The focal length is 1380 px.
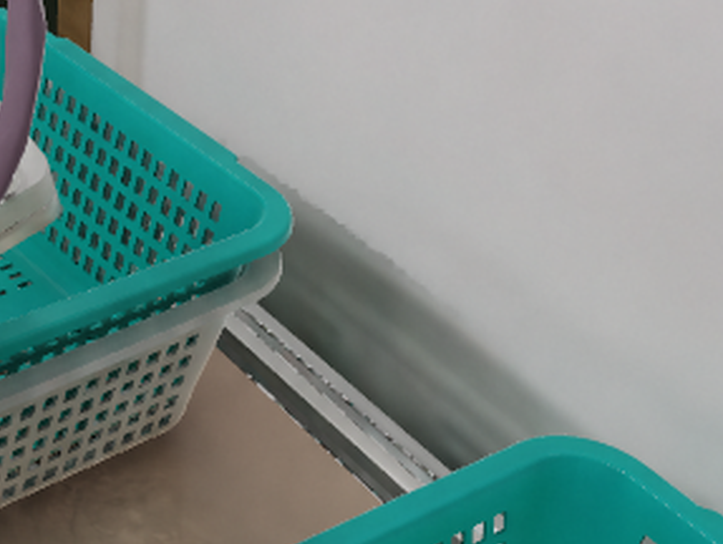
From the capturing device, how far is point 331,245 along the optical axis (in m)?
0.796

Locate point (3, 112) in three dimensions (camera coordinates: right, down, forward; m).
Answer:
(-0.070, -0.031, 0.267)

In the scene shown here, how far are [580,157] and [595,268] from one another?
51mm

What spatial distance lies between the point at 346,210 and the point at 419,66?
0.111m

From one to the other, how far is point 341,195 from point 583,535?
11.76 inches

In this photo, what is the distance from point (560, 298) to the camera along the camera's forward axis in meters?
0.665

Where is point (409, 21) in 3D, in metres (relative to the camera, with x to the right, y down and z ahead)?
(0.023, -0.125, 0.693)

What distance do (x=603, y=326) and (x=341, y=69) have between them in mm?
205

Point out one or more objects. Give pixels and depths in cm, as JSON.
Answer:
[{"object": "teal plastic basket", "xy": [560, 530], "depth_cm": 53.1}]

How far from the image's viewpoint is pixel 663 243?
0.607 m

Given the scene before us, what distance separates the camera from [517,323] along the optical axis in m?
0.692

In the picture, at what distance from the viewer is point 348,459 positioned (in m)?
0.722

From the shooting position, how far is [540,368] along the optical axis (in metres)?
0.689

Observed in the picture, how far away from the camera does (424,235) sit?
72.9 cm

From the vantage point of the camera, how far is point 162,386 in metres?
0.608
